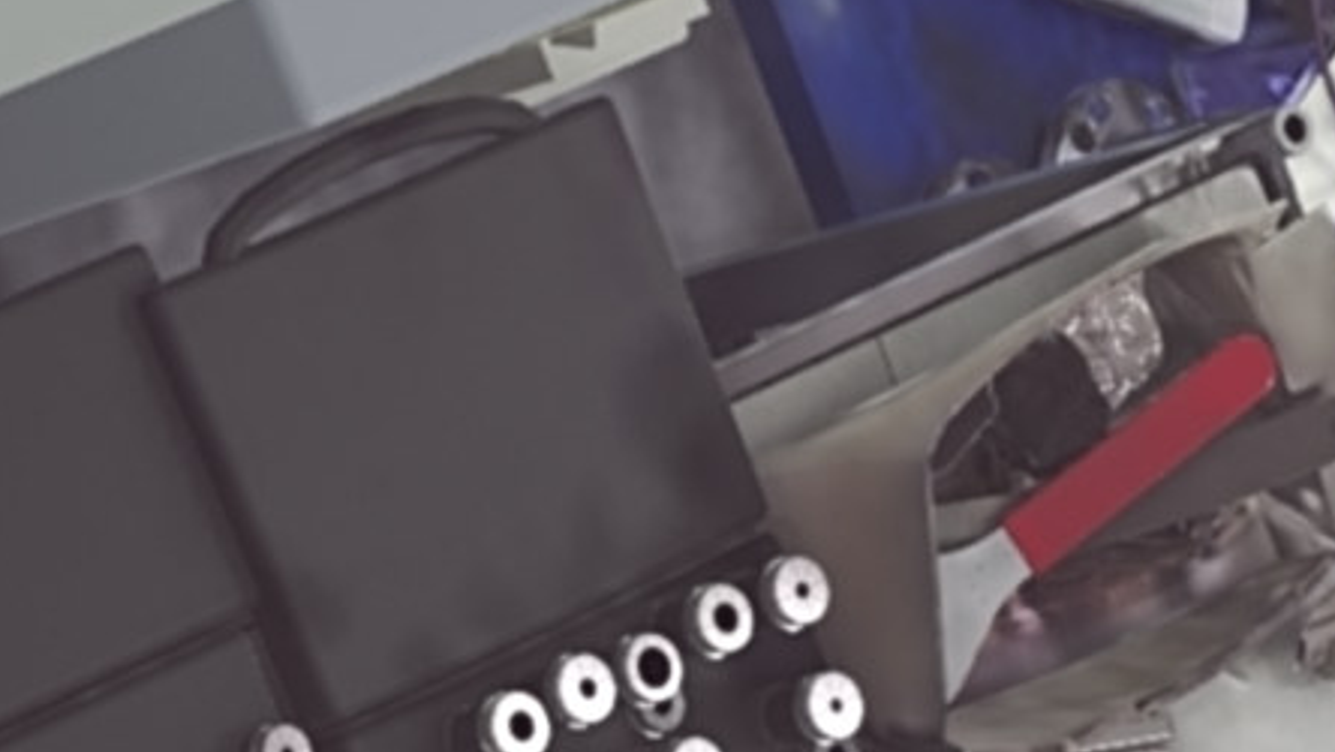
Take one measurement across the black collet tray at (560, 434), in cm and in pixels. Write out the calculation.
Actual span ~ 22.0 cm
Edge pixels: (346, 132), (537, 631)
Span in the image = sqrt((537 - 346)**2 + (631 - 132)**2) = 534 px
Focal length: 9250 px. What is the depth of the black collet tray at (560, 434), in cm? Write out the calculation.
Distance = focal length * actual span / span in the image = 9250 * 22.0 / 534 = 381.1 cm
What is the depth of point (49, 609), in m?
3.707
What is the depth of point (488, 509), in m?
3.827
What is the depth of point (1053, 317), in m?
3.929
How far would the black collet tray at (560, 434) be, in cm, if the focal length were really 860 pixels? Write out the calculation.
Distance = focal length * actual span / span in the image = 860 * 22.0 / 534 = 35.4 cm
